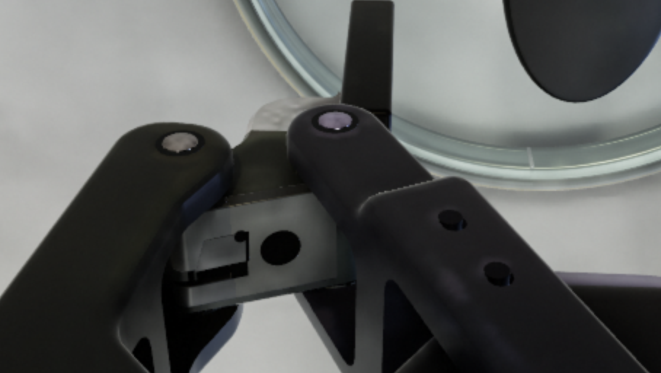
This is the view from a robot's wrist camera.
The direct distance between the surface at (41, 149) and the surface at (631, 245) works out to 177 mm.
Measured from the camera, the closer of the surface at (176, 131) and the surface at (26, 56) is the surface at (176, 131).
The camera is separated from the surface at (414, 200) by 100 mm.
